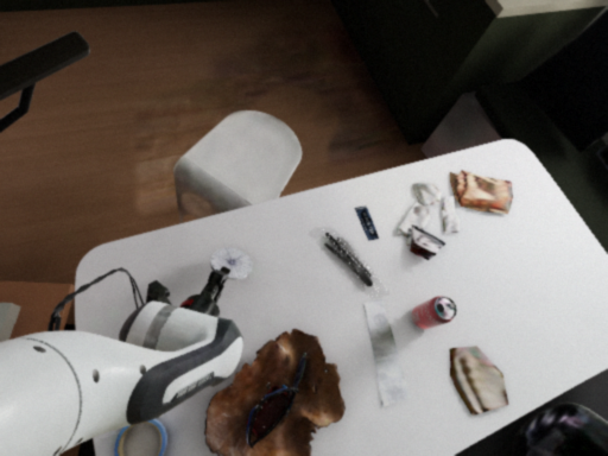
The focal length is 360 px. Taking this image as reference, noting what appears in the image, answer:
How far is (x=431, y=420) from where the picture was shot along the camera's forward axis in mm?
858

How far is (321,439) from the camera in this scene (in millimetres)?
798

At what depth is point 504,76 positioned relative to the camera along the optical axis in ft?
6.052

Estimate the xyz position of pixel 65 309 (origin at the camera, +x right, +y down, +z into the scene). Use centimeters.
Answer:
(-53.4, 18.2, 80.4)

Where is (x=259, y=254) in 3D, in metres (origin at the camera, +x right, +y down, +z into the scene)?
(-0.118, 0.071, 0.953)

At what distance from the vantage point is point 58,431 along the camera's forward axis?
0.281 m

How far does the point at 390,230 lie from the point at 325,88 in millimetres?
1520

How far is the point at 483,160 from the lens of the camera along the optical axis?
1.250 metres

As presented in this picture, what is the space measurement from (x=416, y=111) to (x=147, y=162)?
1461 mm

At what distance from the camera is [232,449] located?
2.391ft

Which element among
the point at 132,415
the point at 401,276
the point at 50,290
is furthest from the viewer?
the point at 401,276

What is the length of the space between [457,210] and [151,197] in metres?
1.382

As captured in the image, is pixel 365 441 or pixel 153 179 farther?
pixel 153 179

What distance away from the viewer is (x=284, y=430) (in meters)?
0.775

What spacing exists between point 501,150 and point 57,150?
6.514ft

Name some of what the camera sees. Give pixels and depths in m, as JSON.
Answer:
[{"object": "flat polygonal slab", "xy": [477, 371], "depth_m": 0.919}, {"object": "orange brown slab", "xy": [501, 195], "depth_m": 1.177}, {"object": "dark sticks", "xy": [356, 272], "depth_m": 0.970}, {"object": "glasses", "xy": [255, 409], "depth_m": 0.744}, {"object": "white strip", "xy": [375, 317], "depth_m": 0.938}]

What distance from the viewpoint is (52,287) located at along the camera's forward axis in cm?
81.1

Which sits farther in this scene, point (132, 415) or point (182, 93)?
point (182, 93)
